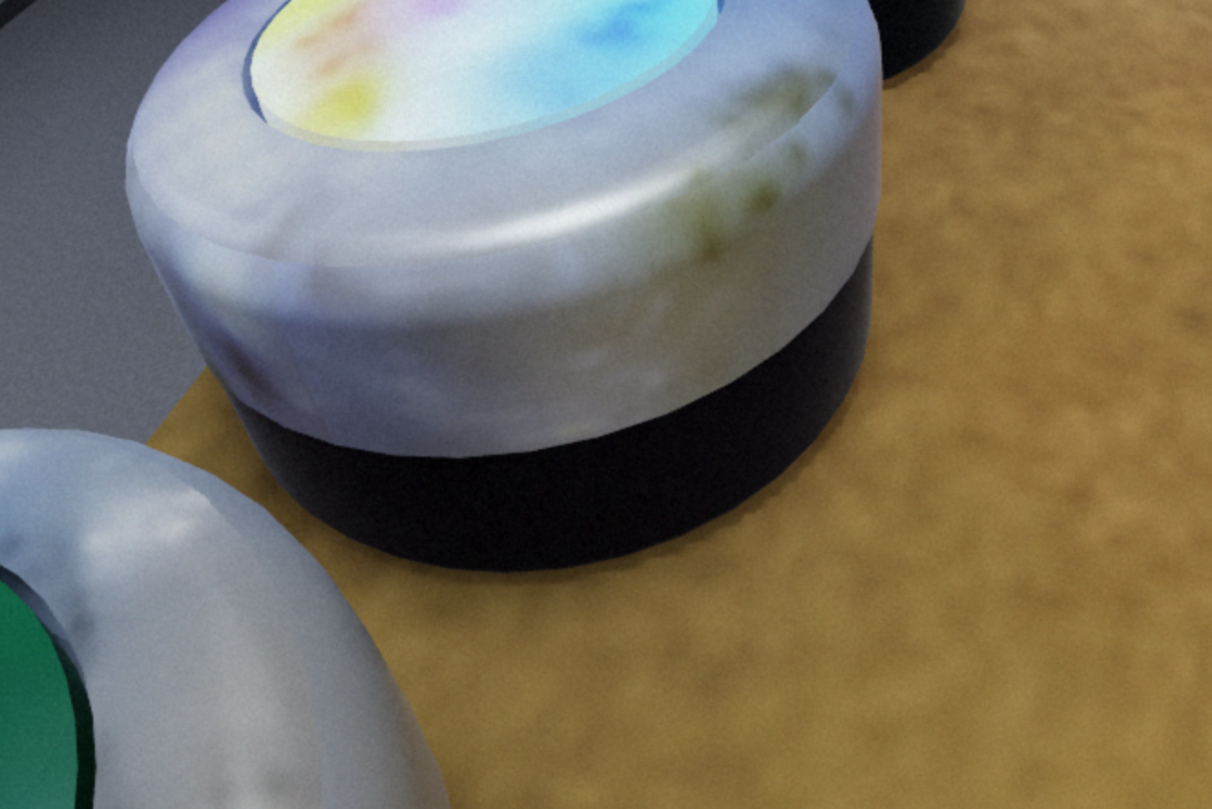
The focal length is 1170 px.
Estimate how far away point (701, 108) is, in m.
0.09
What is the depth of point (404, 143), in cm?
8.8
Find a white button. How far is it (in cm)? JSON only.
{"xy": [544, 331], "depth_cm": 8.3}
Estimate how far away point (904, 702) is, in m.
0.09
